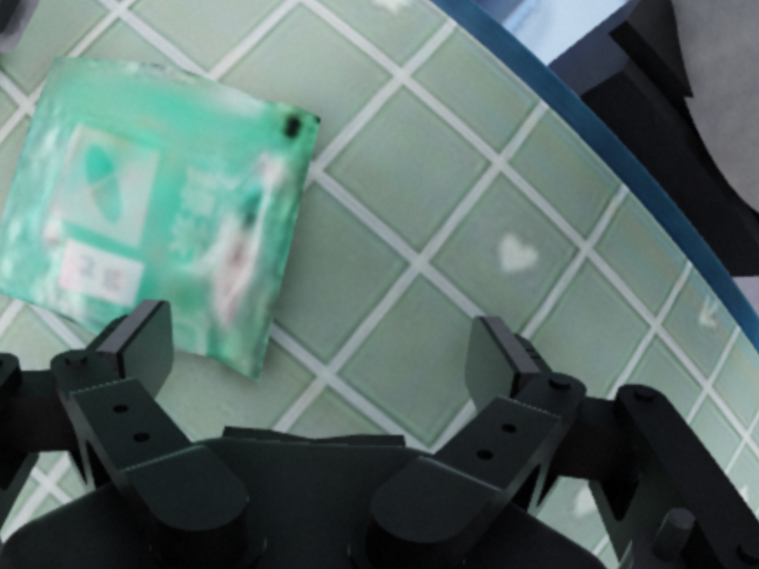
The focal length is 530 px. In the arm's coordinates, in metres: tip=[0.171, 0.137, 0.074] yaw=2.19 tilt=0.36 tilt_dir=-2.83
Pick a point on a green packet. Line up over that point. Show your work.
Green packet: pixel (117, 195)
Going straight down, the gripper lands at: (312, 326)
Error right in the picture: about -0.068 m
Error up in the picture: about 0.040 m
Picture right, in the arm's axes = (cos(yaw), sin(yaw)) = (cos(2.19), sin(2.19)) = (-0.580, 0.814)
Picture up, in the arm's axes = (-sin(yaw), cos(yaw)) = (-0.814, -0.580)
Move = error right * picture right + error up * picture up = -0.068 * (-0.580, 0.814) + 0.040 * (-0.814, -0.580) = (0.007, -0.079) m
Target = tip + move = (0.171, 0.137) + (0.007, -0.079) = (0.178, 0.058) m
Length of the move = sqrt(0.007^2 + (-0.079)^2) = 0.079 m
Lined up already (within 0.02 m)? 0.079 >= 0.02, so no
